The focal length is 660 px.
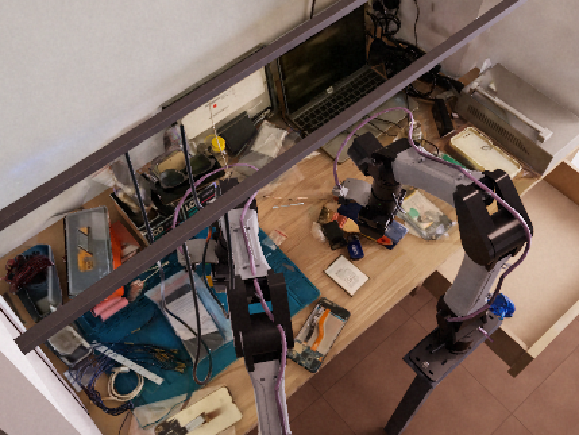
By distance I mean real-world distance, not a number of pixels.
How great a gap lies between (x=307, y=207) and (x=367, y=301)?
0.26 metres

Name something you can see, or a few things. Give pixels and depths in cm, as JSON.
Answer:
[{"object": "blue silicone mat", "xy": [112, 328], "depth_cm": 135.4}, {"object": "grey rework station", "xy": [504, 101], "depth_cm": 160.7}]

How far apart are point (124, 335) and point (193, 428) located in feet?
0.79

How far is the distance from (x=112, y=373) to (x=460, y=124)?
1016 millimetres

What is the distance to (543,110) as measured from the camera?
1598 millimetres

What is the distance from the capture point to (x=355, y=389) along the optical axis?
206.7 cm

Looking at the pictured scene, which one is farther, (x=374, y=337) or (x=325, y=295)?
(x=374, y=337)

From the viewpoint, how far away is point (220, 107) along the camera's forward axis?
5.028ft

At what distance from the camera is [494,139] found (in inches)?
64.53

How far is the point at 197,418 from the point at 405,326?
107.1 centimetres

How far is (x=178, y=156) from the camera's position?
57.90 inches

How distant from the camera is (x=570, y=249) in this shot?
1.66m

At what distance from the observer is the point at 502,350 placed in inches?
58.52

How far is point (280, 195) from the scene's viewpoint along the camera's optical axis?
154.2cm

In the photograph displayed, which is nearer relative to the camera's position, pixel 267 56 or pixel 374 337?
pixel 267 56

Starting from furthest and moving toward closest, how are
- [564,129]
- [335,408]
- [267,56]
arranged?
[335,408] > [564,129] > [267,56]

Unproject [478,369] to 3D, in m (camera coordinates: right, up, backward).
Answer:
(0.582, -0.469, -2.117)

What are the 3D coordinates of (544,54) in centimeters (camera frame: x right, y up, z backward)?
(59.8, 38.4, -158.1)
